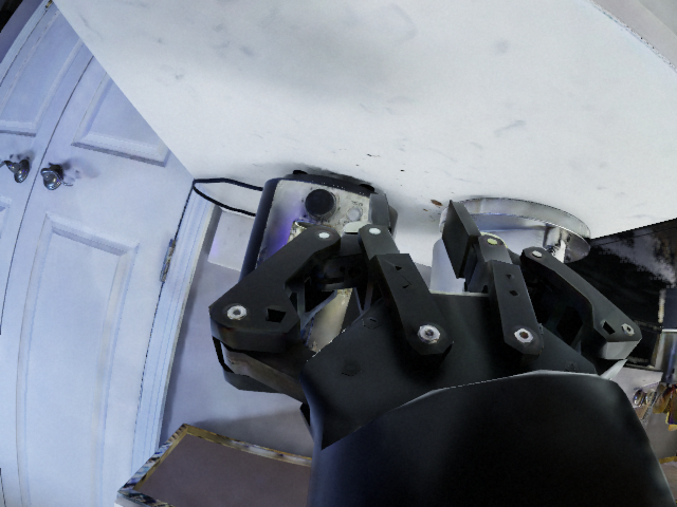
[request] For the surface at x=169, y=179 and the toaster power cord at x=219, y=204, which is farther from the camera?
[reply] the surface at x=169, y=179
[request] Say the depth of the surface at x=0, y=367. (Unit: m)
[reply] 0.571 metres
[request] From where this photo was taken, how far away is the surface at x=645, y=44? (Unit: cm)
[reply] 8.5 centimetres
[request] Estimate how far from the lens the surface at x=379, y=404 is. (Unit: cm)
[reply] 6.7 centimetres
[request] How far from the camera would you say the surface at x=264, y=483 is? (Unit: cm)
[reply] 53.8 centimetres
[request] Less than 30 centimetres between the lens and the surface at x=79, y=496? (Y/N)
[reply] N
